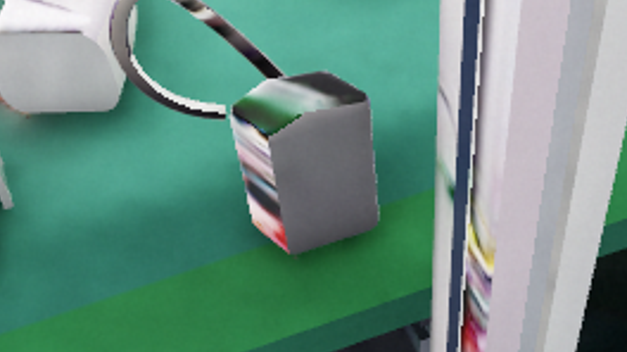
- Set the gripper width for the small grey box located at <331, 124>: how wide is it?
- ~51 millimetres
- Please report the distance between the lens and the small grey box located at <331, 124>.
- ~351 millimetres
